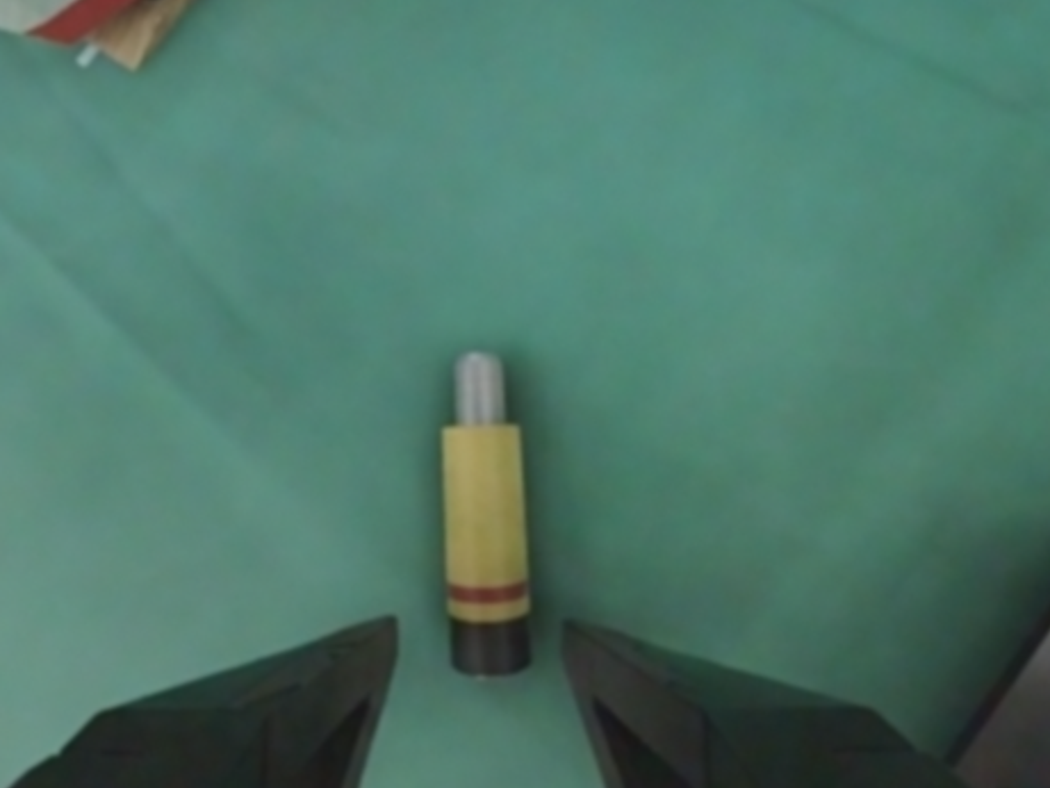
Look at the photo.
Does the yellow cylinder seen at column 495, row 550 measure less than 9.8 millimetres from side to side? no
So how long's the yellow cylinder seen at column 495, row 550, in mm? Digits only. 83
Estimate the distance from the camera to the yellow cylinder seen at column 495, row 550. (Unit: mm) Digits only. 133
